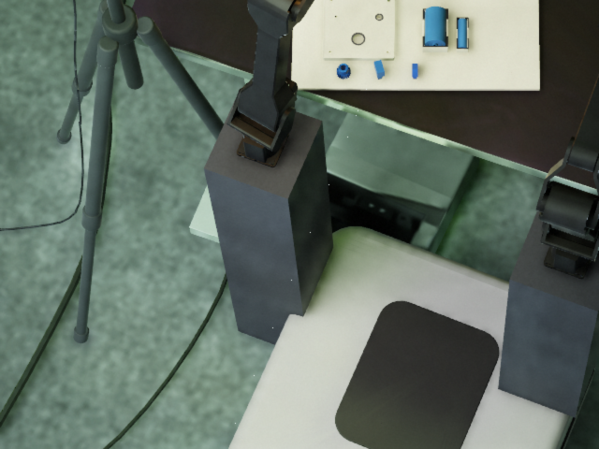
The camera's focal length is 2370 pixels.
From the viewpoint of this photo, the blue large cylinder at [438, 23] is 3.7 m away.
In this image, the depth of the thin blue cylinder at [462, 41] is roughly 3.7 m.
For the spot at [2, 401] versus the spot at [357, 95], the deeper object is the spot at [2, 401].
